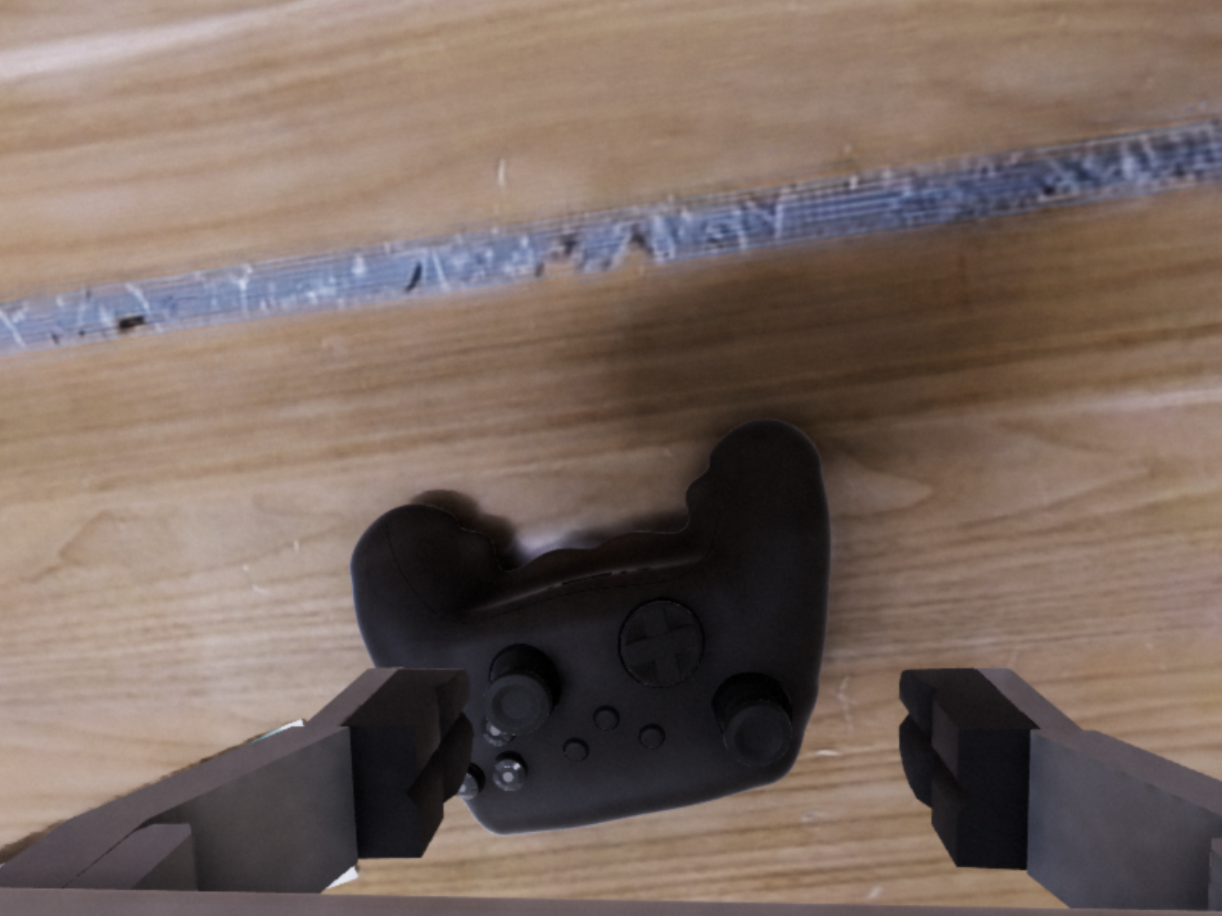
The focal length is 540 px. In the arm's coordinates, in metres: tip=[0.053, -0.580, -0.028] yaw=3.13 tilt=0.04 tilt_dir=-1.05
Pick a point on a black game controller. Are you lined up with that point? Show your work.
Black game controller: pixel (722, 690)
Where the gripper would land: (686, 570)
Offset right in the image: about 0.010 m
Offset up in the image: about -0.032 m
Image right, in the arm's axes = (cos(yaw), sin(yaw)) = (cos(3.13), sin(3.13)) = (-1.000, 0.012)
Image up, in the arm's axes = (-sin(yaw), cos(yaw)) = (-0.012, -1.000)
Move = offset right * image right + offset up * image up = 0.010 * (-1.000, 0.012) + (-0.032) * (-0.012, -1.000) = (-0.010, 0.032) m
Goal = tip + move = (0.053, -0.580) + (-0.010, 0.032) = (0.043, -0.548) m
Distance to move = sqrt((-0.010)^2 + 0.032^2) = 0.034 m
Lined up (within 0.02 m)? 0.034 >= 0.02, so no
